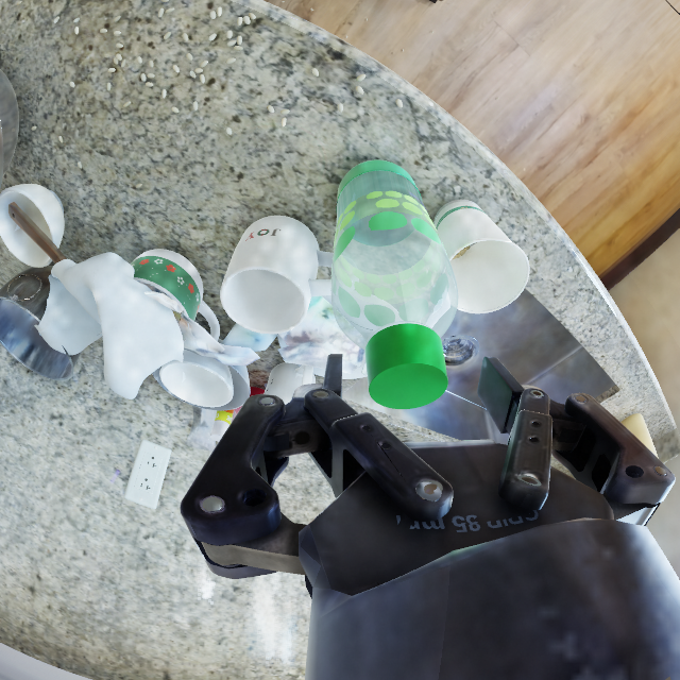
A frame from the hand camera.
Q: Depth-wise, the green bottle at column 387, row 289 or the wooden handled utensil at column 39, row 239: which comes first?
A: In this photo, of the green bottle at column 387, row 289 and the wooden handled utensil at column 39, row 239, the one closer to the camera is the green bottle.
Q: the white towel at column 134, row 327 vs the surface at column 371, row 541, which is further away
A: Out of the white towel at column 134, row 327 and the surface at column 371, row 541, the one further from the camera is the white towel at column 134, row 327.
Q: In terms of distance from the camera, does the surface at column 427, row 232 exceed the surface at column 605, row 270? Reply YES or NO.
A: NO.
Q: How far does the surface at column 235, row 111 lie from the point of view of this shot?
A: Looking through the camera, the surface at column 235, row 111 is about 27.4 cm away.
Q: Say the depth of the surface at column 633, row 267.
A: The distance between the camera and the surface at column 633, row 267 comes out to 121.1 cm.
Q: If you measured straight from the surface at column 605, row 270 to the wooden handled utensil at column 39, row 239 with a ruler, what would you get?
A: The 3D distance between the surface at column 605, row 270 and the wooden handled utensil at column 39, row 239 comes to 204.3 cm.
